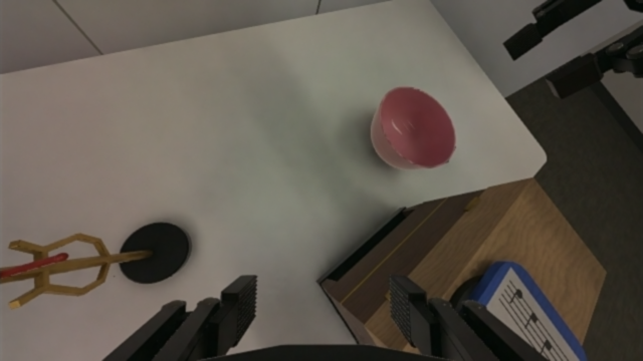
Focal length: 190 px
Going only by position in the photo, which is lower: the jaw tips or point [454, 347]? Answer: point [454, 347]
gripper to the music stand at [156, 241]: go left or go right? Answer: left
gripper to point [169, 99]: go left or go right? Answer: left
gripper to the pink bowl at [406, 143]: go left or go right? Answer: right
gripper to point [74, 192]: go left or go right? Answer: left
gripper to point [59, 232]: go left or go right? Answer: left
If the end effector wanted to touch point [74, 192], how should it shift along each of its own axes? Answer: left 304 mm / up 59 mm / forward 144 mm
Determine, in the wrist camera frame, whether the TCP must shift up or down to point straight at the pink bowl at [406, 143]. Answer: up
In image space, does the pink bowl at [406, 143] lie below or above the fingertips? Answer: above
